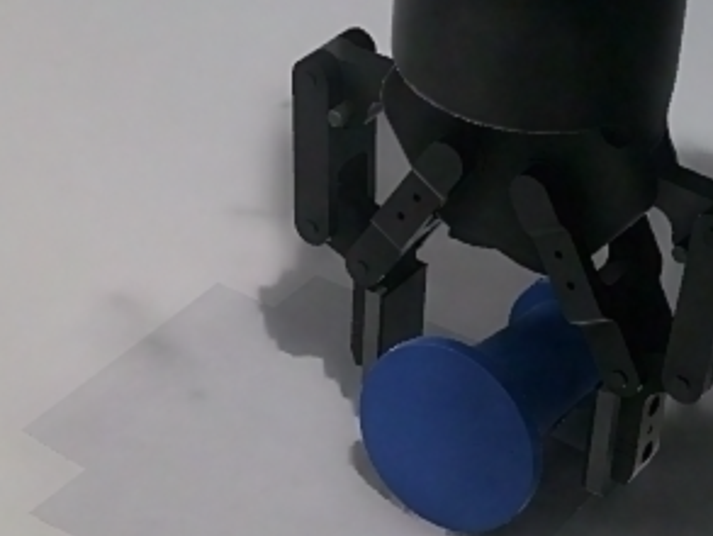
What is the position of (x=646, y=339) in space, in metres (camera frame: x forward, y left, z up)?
(0.619, -0.078, -0.019)

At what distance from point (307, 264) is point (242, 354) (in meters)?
0.055

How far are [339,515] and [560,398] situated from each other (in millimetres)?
71

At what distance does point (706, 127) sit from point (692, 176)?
260 millimetres

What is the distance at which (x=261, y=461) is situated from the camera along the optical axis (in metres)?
0.673

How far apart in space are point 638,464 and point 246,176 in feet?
0.720

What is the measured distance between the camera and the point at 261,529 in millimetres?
648

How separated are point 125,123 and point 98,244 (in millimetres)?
79

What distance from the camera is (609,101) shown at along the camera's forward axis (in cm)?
56.7

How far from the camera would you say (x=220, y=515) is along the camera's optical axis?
0.652 m

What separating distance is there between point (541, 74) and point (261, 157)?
0.266 meters

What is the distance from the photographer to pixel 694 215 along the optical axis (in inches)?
23.06

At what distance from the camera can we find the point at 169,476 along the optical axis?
2.182ft

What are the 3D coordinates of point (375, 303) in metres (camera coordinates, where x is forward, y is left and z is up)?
(0.657, -0.006, -0.010)

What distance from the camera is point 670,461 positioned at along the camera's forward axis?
0.682 metres

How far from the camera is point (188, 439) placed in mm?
679

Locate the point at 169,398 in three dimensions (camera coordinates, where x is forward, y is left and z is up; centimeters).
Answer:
(69.5, 5.6, -3.9)

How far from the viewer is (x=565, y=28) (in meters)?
0.552
